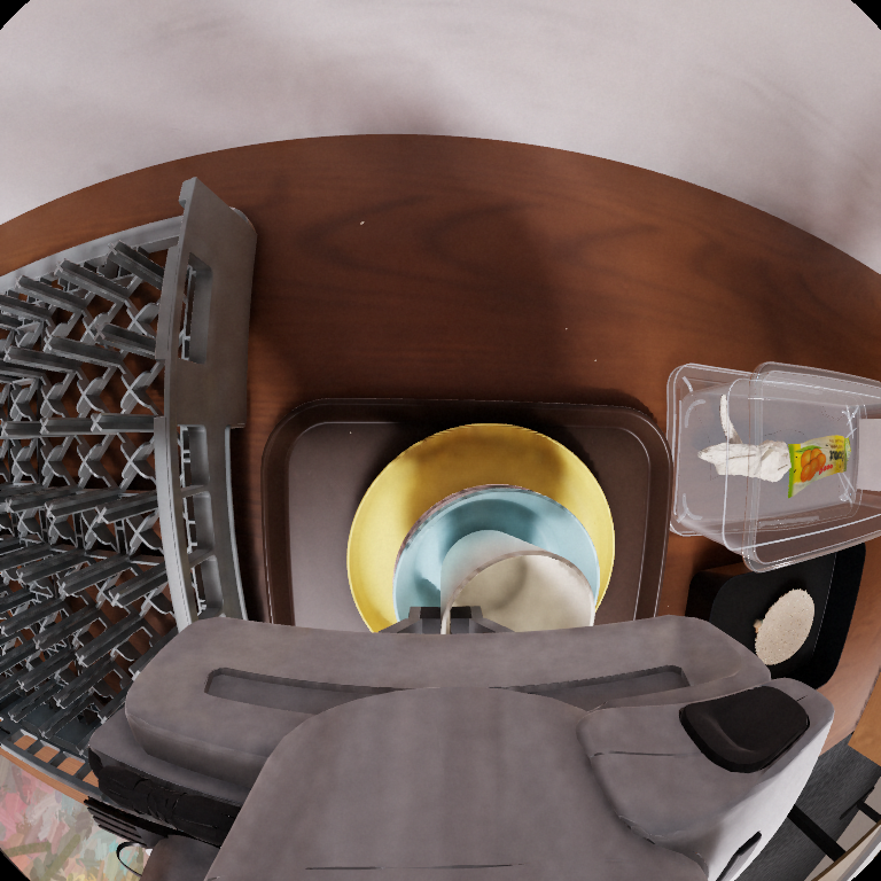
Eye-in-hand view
How far must I push the gripper forward so the fingertips line up with the clear plastic bin at <724, 411>? I need it in cm. A rough figure will do. Format: JSON
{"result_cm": 4}

What's the approach distance from the fingertips to the grey dishwasher rack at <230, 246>? I need it in cm. A rough figure will do. Format: JSON
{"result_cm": 4}

Question for the scene: gripper goes 30 centimetres ahead in its facing direction — is the clear plastic container at <820, 493> still beyond it? Format: JSON
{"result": false}

Based on the wrist camera, what up or down move of the end effector aligns it with the clear plastic container at <820, 493>? I need it in cm. A rough figure will do. Format: JSON Use signs: + is down.
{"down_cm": -3}

Calculate the gripper-frame translation, excluding approach, that aligns the gripper with the clear plastic bin at <724, 411>. I need it in cm. A rough figure will do. Format: JSON Count right and down as positive.
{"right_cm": 19, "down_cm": -11}

In the gripper's camera frame: up or down to point at the grey dishwasher rack? Format: JSON
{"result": "up"}

